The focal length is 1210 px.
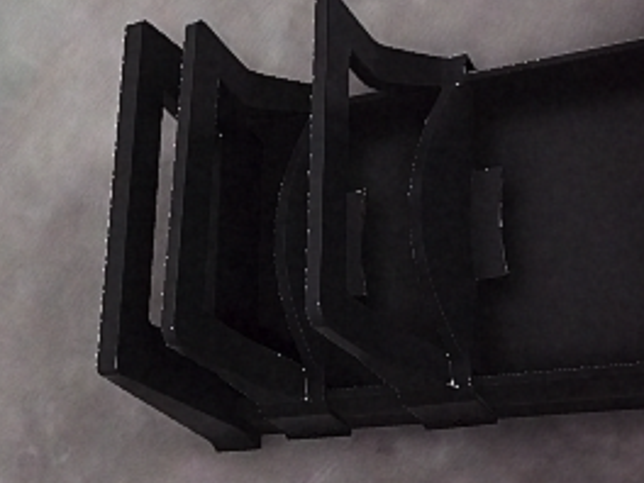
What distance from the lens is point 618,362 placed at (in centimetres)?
34.6

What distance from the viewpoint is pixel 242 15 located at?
0.463 m

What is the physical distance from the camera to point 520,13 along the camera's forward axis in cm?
41.5

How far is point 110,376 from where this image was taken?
32.8 centimetres

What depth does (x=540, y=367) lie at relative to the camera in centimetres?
35.4

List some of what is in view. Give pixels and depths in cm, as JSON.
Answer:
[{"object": "black plate rack", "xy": [315, 232], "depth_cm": 31.7}]

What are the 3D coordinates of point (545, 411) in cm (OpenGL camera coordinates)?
(6.3, -4.9, -35.2)

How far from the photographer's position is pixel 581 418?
1.149ft

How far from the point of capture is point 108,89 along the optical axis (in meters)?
0.475

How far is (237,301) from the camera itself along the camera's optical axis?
0.384 metres
